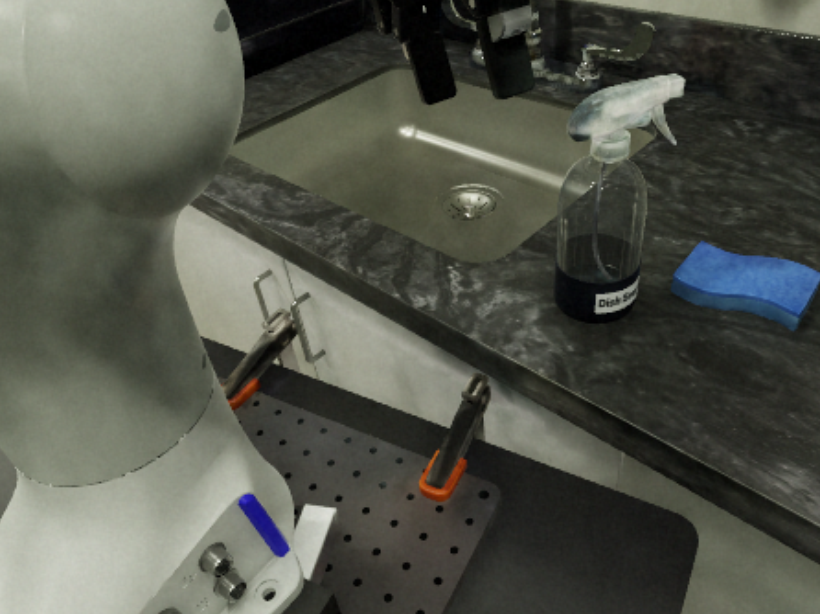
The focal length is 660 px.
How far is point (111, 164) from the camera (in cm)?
19.2
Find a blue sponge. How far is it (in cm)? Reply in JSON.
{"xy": [752, 287], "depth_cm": 60.4}
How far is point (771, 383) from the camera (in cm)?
54.4
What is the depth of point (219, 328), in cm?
117.7
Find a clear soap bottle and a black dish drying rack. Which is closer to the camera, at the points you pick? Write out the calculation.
Clear soap bottle: pixel (609, 208), depth ≈ 53.4 cm
Black dish drying rack: pixel (261, 13), depth ≈ 118.3 cm
Depths: 53.4 < 118.3
Closer to the camera: clear soap bottle
